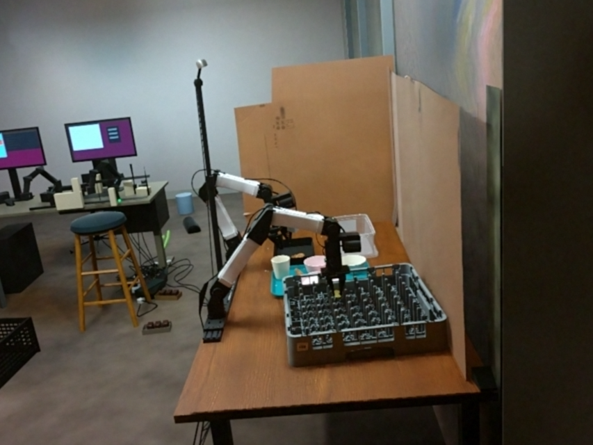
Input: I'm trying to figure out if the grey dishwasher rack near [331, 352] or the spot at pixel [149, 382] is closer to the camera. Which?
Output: The grey dishwasher rack near [331, 352].
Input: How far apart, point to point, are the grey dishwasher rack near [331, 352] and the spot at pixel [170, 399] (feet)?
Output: ~5.1 ft.
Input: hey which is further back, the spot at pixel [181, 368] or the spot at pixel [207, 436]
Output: The spot at pixel [181, 368].
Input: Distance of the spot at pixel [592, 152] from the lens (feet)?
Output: ~4.6 ft.
